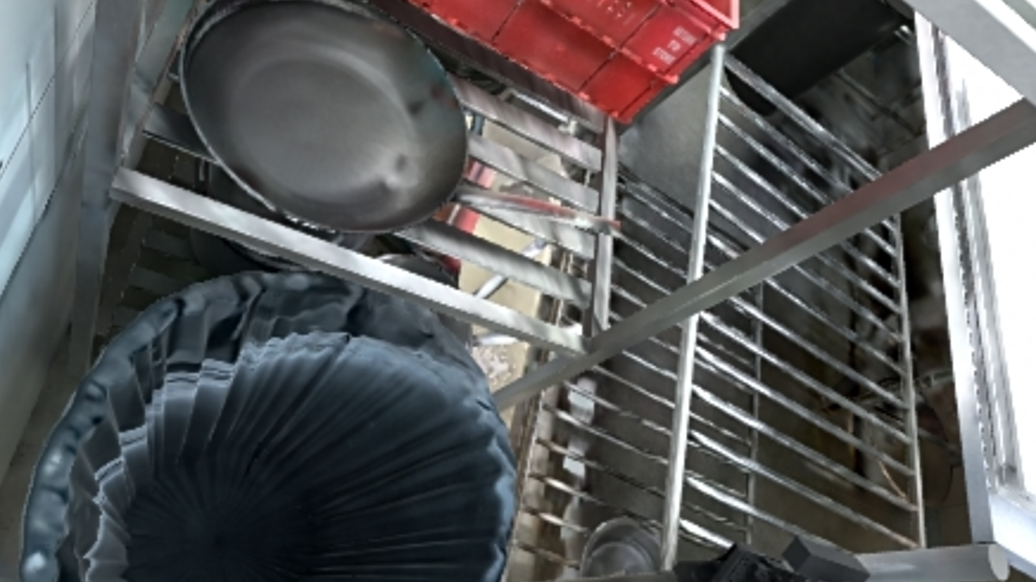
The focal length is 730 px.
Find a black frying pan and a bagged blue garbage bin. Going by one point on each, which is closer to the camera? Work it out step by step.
Black frying pan: pixel (288, 105), depth ≈ 84.8 cm
Bagged blue garbage bin: pixel (186, 511), depth ≈ 121.2 cm
Comparison: 84.8 < 121.2
Answer: black frying pan
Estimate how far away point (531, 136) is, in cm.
104.8
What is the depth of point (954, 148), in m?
0.574
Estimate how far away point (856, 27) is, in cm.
235.6
